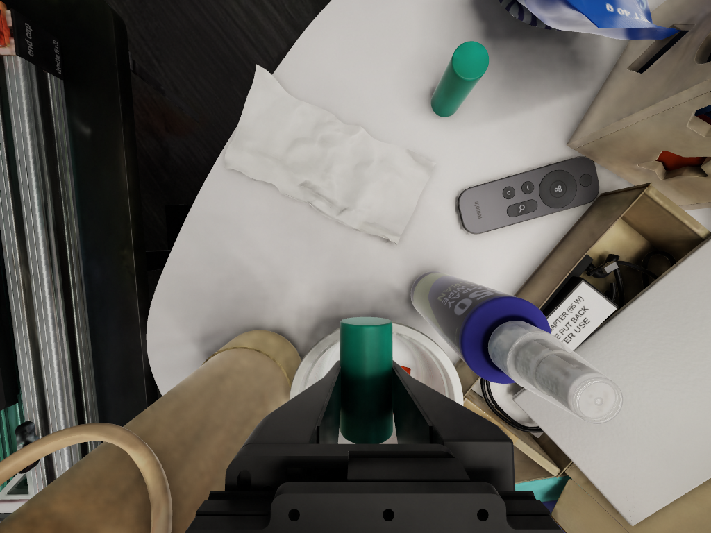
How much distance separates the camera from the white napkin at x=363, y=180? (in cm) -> 26.3 centimeters.
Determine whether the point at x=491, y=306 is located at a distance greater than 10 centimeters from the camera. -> Yes.
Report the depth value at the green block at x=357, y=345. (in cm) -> 13.0 centimeters.
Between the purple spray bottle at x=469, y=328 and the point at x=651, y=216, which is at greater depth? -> The point at x=651, y=216.
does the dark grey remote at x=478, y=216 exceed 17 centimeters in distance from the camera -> Yes.
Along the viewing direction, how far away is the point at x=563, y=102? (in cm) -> 26.2 centimeters.
